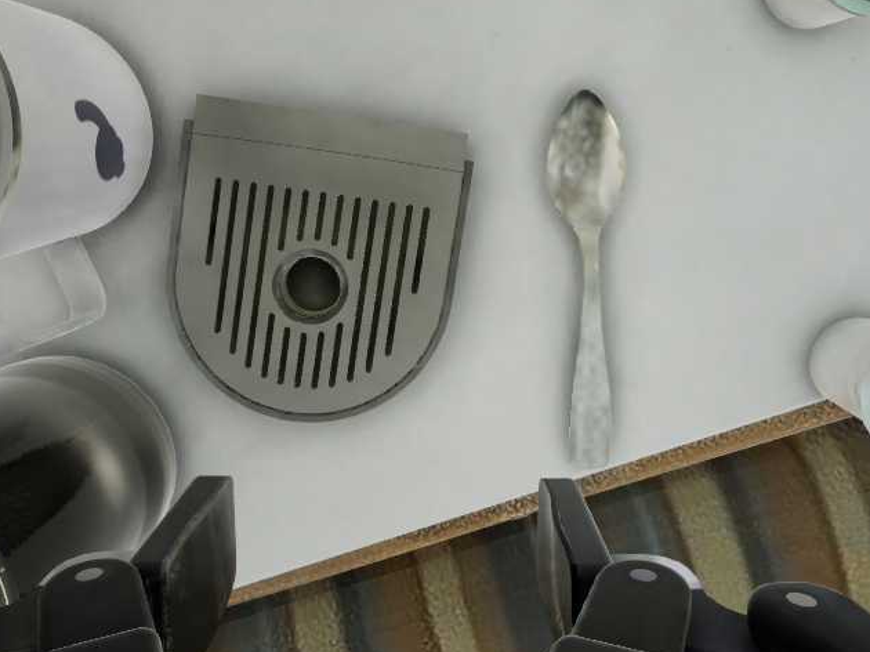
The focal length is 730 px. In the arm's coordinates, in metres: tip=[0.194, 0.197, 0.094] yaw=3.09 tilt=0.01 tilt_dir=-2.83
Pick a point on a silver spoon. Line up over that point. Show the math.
Silver spoon: at (595, 163)
Spot straight below the gripper: (405, 366)
Gap right in the picture ≈ 0.075 m
Gap up in the picture ≈ 0.076 m
Picture right, in the arm's axes = (cos(yaw), sin(yaw)) = (cos(3.09), sin(3.09)) = (-0.999, 0.052)
Picture up, in the arm's axes = (-sin(yaw), cos(yaw)) = (-0.052, -0.999)
Move = gap right × picture right + gap up × picture up = 0.075 × (-0.999, 0.052) + 0.076 × (-0.052, -0.999) = (-0.079, -0.072) m
Target = tip + move = (0.194, 0.197) + (-0.079, -0.072) = (0.115, 0.125) m
Length of the move = √((-0.079)² + (-0.072)²) = 0.107 m
Lined up before the move (within 0.02 m)? 0.107 ≥ 0.02, so no
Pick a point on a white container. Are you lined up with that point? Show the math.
White container: at (79, 101)
Spot straight below the gripper: (405, 366)
Gap right in the picture ≈ -0.101 m
Gap up in the picture ≈ 0.093 m
Picture right, in the arm's axes = (cos(yaw), sin(yaw)) = (cos(3.09), sin(3.09)) = (-0.999, 0.052)
Picture up, in the arm's axes = (-sin(yaw), cos(yaw)) = (-0.052, -0.999)
Move = gap right × picture right + gap up × picture up = -0.101 × (-0.999, 0.052) + 0.093 × (-0.052, -0.999) = (0.096, -0.098) m
Target = tip + move = (0.194, 0.197) + (0.096, -0.098) = (0.290, 0.099) m
Length of the move = √(0.096² + (-0.098)²) = 0.137 m
Lined up (within 0.02 m)? 0.137 ≥ 0.02, so no
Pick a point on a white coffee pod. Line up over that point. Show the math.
White coffee pod: at (862, 340)
Spot straight below the gripper: (405, 366)
Gap right in the picture ≈ 0.171 m
Gap up in the picture ≈ 0.010 m
Picture right, in the arm's axes = (cos(yaw), sin(yaw)) = (cos(3.09), sin(3.09)) = (-0.999, 0.052)
Picture up, in the arm's axes = (-sin(yaw), cos(yaw)) = (-0.052, -0.999)
Move = gap right × picture right + gap up × picture up = 0.171 × (-0.999, 0.052) + 0.010 × (-0.052, -0.999) = (-0.171, -0.001) m
Target = tip + move = (0.194, 0.197) + (-0.171, -0.001) = (0.023, 0.196) m
Length of the move = √((-0.171)² + (-0.001)²) = 0.171 m
Lined up before the move (within 0.02 m)? 0.171 ≥ 0.02, so no
